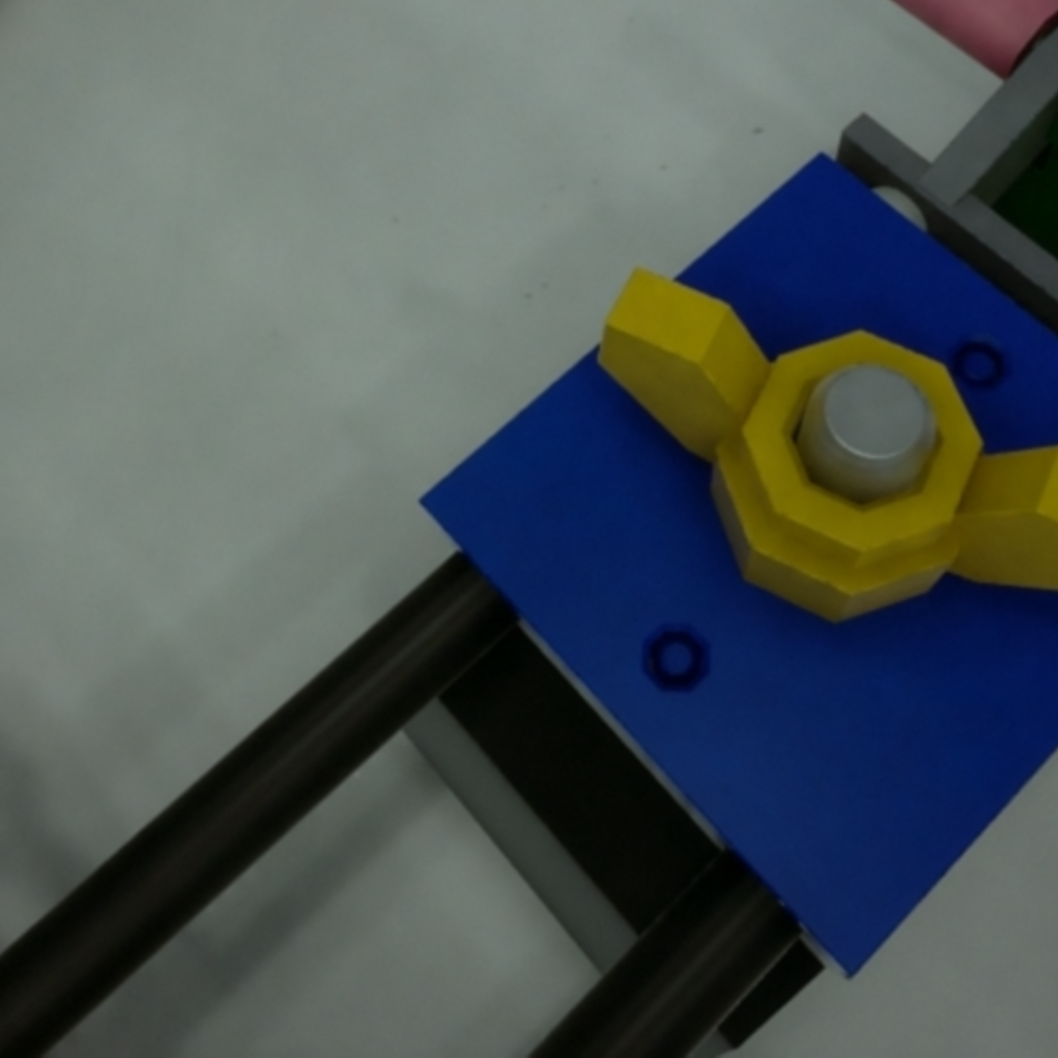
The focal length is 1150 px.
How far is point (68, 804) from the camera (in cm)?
24.8
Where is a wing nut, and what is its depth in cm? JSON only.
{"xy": [753, 456], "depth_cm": 14.6}
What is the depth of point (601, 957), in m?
0.222
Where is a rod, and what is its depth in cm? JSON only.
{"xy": [41, 1010], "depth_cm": 15.5}
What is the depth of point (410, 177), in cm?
31.3
